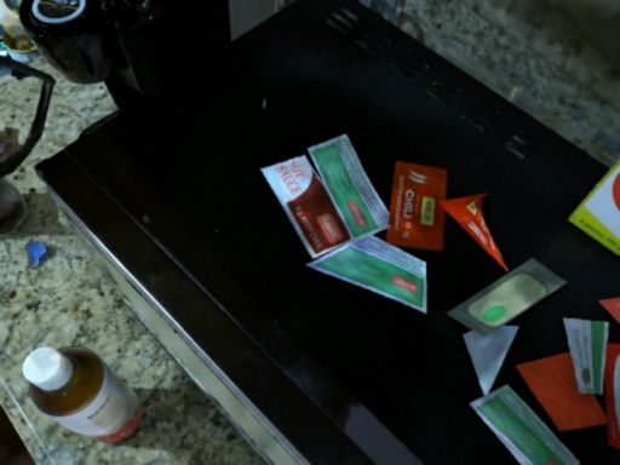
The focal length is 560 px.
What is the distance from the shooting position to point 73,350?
0.50 meters

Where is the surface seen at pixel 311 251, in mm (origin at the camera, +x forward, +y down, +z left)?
(414, 14, -1)

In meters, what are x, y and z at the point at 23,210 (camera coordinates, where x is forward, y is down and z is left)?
(0.732, -0.029, 0.375)

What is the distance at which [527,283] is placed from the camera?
15.90 inches

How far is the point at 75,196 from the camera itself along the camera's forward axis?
43.3cm

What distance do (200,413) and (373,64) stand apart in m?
0.42

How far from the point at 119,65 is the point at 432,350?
1.517 feet

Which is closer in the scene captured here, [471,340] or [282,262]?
[471,340]

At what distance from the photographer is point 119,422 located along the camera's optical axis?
56.4cm

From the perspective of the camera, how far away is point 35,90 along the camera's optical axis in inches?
34.02

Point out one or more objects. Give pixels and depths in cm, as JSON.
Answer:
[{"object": "sachet", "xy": [560, 372], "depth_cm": 37.6}, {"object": "flat packet", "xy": [356, 268], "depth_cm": 40.6}]

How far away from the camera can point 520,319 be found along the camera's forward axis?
1.299 feet

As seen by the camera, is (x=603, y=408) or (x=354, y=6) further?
(x=354, y=6)

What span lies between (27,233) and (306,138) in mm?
469

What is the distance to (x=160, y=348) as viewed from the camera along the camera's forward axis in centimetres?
67.1

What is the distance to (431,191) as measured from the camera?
17.40 inches

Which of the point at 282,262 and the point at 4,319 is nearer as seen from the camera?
the point at 282,262

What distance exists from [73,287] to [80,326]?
55mm
